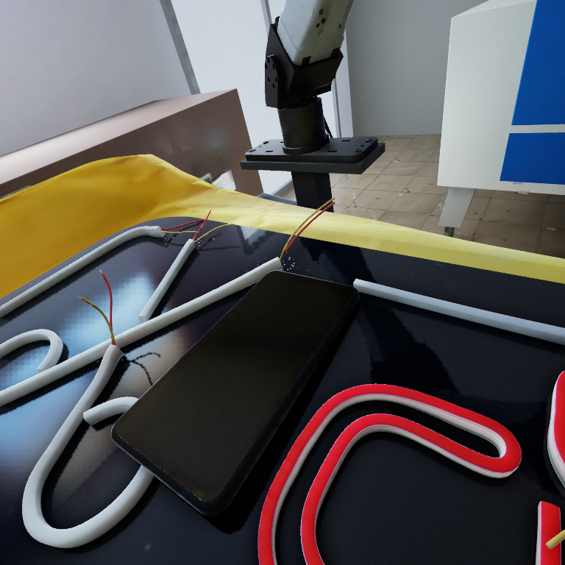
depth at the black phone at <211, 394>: 17.8 cm.
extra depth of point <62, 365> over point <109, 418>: 3.4 cm.
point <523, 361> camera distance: 17.2 cm.
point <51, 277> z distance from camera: 34.3 cm.
